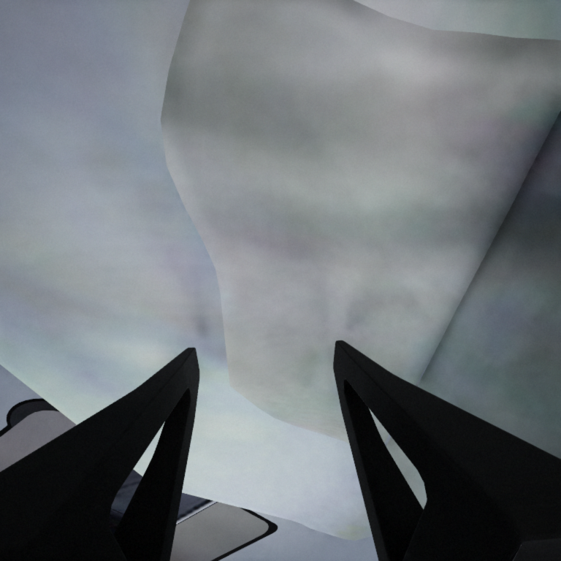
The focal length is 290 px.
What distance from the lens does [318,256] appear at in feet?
0.356

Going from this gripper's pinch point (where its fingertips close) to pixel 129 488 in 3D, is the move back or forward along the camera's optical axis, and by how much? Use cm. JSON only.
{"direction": "forward", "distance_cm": 5.4}

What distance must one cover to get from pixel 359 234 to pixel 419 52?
5.4 centimetres

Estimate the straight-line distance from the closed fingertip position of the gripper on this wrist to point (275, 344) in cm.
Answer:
1.2

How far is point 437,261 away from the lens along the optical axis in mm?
114

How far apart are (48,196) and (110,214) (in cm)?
1.8

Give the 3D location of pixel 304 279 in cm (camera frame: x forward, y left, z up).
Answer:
(11.2, -0.9, 0.0)

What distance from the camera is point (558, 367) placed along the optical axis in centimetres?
8.5

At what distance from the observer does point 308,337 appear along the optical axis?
0.411ft

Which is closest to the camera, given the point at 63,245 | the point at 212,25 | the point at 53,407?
the point at 212,25

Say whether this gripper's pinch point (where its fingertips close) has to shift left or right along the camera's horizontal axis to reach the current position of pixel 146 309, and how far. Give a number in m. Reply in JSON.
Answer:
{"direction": "left", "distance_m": 0.046}

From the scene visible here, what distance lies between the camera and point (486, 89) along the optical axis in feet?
0.293

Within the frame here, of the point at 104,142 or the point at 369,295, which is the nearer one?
the point at 104,142

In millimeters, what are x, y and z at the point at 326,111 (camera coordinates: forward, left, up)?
(87, -14, 51)

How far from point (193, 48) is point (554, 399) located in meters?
0.141

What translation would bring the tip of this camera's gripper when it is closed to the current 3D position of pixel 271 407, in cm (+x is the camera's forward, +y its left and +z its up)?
(2.9, -0.1, -3.3)

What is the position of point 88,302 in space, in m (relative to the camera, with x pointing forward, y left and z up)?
(0.109, 0.071, -0.008)

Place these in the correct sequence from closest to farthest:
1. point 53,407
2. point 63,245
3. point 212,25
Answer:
point 212,25, point 63,245, point 53,407

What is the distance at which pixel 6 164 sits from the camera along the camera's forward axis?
0.283ft

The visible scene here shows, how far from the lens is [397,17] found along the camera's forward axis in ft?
0.261

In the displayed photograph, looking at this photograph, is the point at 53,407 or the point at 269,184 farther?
the point at 53,407

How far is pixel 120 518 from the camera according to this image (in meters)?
0.181

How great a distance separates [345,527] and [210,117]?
0.263 metres

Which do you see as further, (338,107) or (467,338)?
(467,338)

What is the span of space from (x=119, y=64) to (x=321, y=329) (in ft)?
0.358

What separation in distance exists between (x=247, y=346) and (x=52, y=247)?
78 millimetres

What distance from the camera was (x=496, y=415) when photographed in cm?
10.2
